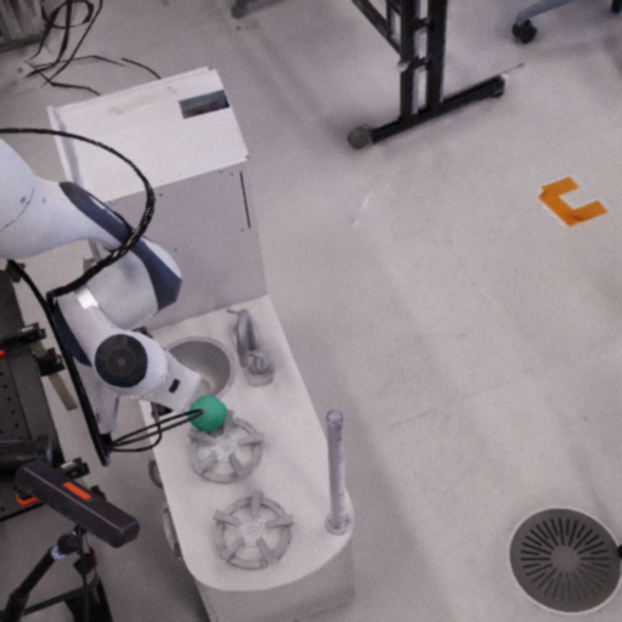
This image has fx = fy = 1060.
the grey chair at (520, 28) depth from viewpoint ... 3.10 m
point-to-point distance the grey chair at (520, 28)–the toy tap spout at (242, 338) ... 1.68 m
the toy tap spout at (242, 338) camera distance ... 1.86 m
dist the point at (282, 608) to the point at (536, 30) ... 1.89 m
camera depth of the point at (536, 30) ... 3.12 m
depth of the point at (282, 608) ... 2.09 m
